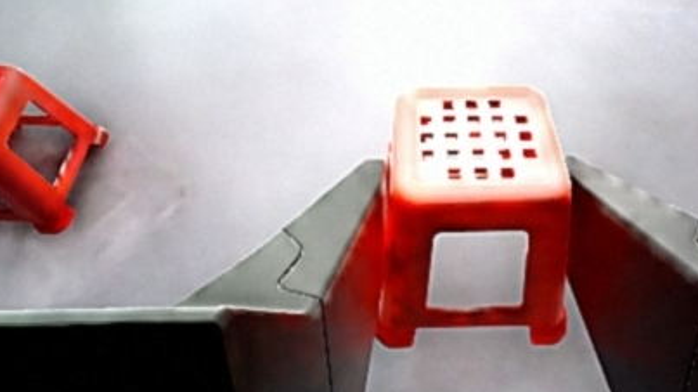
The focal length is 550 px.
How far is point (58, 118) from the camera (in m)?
0.163
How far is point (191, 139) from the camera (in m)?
0.184
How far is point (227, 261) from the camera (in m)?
0.159
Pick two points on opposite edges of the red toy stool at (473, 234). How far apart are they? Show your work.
Real size ≈ 4.5 cm
Edge pixels: (471, 327), (478, 87)
Apparent size = sqrt((478 - 471)^2 + (327 - 87)^2) = 240 px
